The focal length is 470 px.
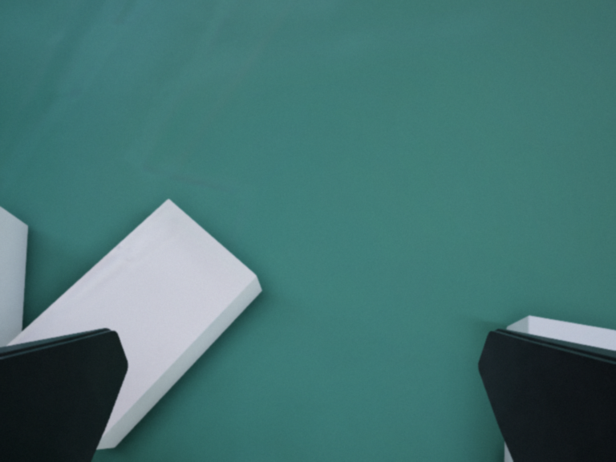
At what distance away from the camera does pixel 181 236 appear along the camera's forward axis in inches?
10.13

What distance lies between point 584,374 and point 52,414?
0.077 metres

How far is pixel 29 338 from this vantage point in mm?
237

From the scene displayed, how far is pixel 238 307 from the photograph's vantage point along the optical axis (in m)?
0.259

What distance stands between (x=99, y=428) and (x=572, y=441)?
0.078 meters

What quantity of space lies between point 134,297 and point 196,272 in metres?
0.034

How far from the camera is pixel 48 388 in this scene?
0.228 feet

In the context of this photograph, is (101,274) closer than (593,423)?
No

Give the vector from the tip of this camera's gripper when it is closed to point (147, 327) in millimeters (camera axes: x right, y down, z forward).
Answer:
(-81, 26, 142)

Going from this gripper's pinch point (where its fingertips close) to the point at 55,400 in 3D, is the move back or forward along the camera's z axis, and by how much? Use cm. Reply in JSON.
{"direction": "back", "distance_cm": 2.5}

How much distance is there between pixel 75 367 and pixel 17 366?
1.5cm

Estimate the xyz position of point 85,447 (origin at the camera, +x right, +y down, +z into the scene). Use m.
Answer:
(-0.039, 0.038, 0.081)

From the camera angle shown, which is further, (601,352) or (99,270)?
(99,270)

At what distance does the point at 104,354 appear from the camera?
0.088m

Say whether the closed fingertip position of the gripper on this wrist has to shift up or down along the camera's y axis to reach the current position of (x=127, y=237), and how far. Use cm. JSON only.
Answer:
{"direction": "up", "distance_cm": 2.0}

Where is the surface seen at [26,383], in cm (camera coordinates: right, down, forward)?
(-3.9, 2.1, 6.4)

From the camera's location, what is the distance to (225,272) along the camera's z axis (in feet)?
0.817

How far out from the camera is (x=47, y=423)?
0.228 ft

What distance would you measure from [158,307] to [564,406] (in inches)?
8.25

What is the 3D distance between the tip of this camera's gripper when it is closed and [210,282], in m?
0.159

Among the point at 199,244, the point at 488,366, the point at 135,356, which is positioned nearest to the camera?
the point at 488,366

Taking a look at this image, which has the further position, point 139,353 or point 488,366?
point 139,353

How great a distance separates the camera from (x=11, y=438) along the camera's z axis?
0.062 metres

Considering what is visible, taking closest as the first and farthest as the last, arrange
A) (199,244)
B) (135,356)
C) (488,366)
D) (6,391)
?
(6,391) < (488,366) < (135,356) < (199,244)

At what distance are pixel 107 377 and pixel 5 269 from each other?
217mm

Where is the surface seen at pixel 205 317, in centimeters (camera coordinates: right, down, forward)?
(-5.3, 4.4, 24.0)

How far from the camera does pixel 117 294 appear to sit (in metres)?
0.245
